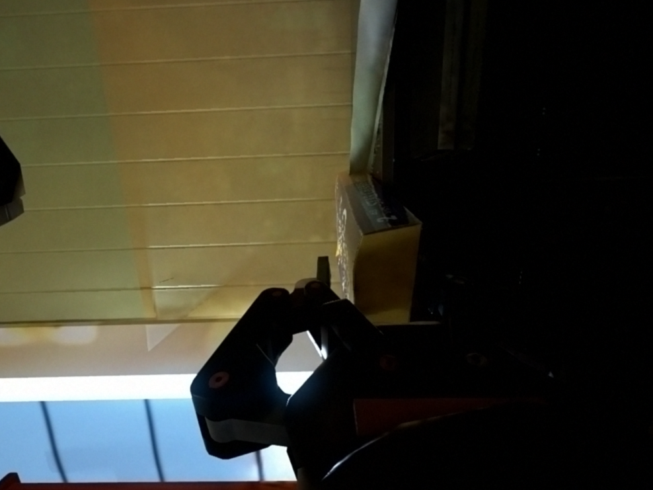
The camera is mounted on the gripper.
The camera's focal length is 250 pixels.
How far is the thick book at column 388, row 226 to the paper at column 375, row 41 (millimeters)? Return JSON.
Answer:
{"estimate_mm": 118}
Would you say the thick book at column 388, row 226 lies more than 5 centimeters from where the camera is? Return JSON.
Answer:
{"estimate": true}
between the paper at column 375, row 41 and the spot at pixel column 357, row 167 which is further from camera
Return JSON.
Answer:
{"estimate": "spot at pixel column 357, row 167"}
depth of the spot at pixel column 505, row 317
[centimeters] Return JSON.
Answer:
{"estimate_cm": 12}
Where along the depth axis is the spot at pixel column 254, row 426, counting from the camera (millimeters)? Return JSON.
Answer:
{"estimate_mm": 70}
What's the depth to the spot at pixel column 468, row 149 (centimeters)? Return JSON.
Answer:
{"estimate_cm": 28}
